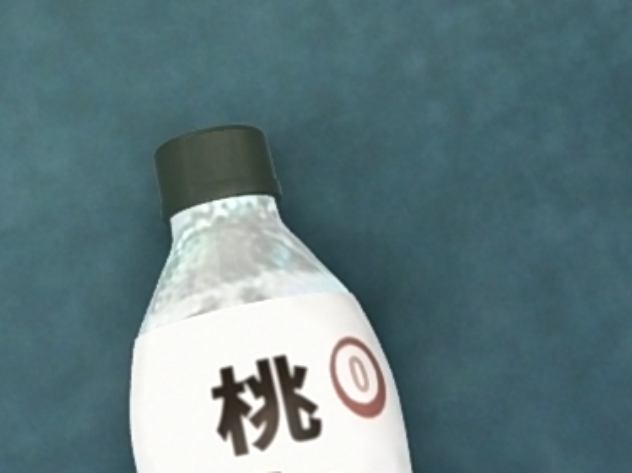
| viewer distance to the spot at (235, 276) | 27.6 cm |
| measured depth of the spot at (530, 93) | 35.2 cm |
| farther from lens, the spot at (36, 324) or the spot at (368, 371) | the spot at (36, 324) |
| 3D dist the spot at (235, 276) to the spot at (174, 71) | 8.9 cm |
